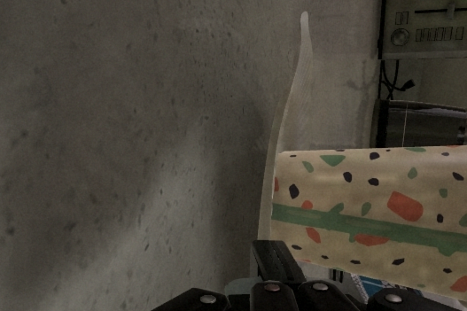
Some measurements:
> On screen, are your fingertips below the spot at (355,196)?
yes
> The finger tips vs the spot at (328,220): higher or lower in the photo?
lower
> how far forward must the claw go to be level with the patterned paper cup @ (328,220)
6.2 centimeters
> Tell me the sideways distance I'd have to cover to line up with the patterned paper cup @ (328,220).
4.2 centimeters right
